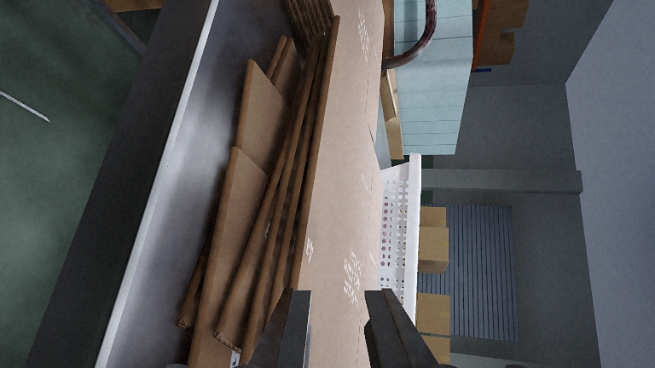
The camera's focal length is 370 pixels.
* **the spot at pixel column 113, row 86 → the trolley near column 387, row 64 length:** 80 centimetres.
* **the spot at pixel column 413, row 186 → the spot at pixel column 211, row 252 length:** 43 centimetres.
* **the spot at pixel column 445, row 22 → the spot at pixel column 274, row 215 length:** 105 centimetres.
